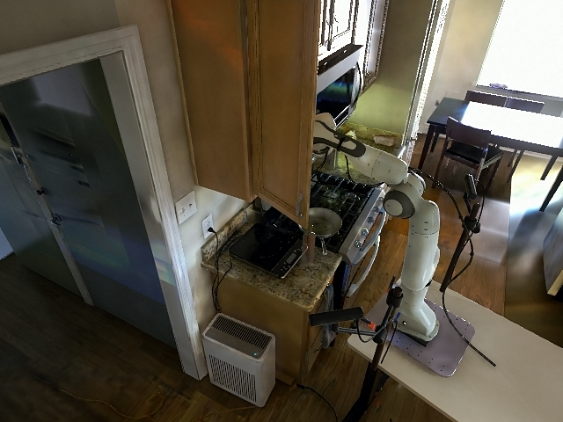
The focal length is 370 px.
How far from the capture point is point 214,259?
2046 millimetres

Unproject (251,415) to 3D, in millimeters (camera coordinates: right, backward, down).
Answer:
(-185, -2256, 1244)

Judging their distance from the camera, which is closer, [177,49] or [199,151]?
[177,49]

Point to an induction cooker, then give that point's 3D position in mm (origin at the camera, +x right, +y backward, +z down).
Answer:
(252, 252), at (-154, -2001, 225)

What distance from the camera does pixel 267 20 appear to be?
1.179m

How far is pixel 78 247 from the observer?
8.089 feet

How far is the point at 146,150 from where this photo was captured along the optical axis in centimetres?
143.4

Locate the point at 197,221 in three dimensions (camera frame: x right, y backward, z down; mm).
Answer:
(-427, -1884, 51)

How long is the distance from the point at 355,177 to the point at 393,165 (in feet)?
4.673

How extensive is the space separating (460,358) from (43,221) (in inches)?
103.32

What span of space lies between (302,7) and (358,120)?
2.285 m

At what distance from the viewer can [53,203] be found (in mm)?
2294

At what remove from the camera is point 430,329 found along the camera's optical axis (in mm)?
1626

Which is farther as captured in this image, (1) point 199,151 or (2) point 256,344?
(2) point 256,344

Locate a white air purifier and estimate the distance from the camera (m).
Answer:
(246, 360), 2.028 m

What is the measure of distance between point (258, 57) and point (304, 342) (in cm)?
149.8

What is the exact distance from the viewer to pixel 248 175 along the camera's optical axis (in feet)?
5.167

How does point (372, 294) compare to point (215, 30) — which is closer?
point (215, 30)

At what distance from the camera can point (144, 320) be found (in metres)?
2.597
